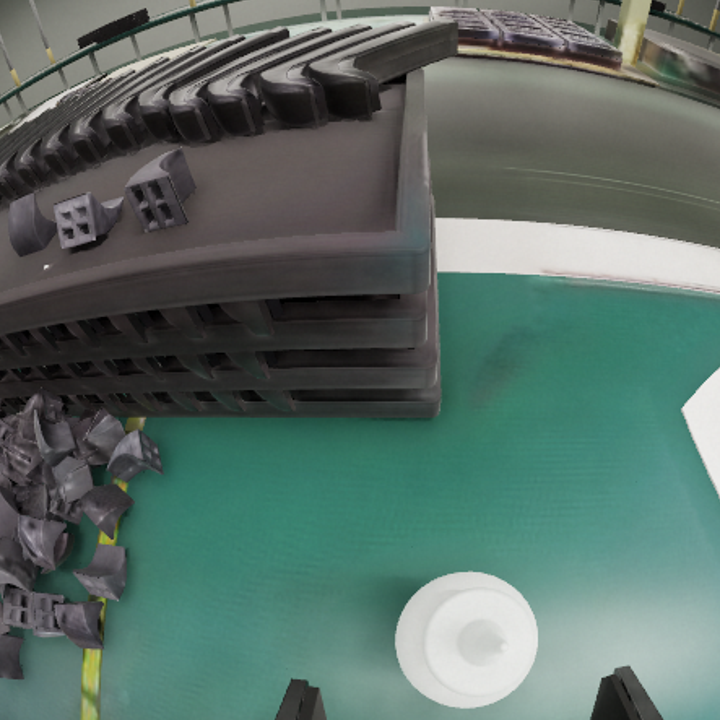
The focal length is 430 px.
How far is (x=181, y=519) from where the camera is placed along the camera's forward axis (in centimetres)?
18.3

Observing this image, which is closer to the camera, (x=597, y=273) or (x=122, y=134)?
(x=122, y=134)

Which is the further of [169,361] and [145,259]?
[169,361]

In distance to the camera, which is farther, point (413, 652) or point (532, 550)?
point (532, 550)

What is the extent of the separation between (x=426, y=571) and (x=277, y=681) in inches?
3.10

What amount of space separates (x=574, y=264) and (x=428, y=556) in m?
0.204

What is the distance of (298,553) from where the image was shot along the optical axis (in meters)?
0.168

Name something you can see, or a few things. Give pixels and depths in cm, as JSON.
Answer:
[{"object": "hooked bar", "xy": [64, 156], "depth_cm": 18.7}]

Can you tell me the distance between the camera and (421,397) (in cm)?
18.7

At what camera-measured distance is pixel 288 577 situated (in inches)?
6.38

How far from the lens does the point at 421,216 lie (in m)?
0.109

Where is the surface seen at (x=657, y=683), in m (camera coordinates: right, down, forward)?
(0.120, 0.132, 0.109)

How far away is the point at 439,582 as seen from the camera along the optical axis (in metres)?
0.097

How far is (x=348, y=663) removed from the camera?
0.138 m

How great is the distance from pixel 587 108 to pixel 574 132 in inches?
4.25

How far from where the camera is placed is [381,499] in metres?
0.178

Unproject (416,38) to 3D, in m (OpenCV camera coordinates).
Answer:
(0.022, -0.166, 0.177)

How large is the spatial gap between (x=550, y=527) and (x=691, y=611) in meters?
0.082
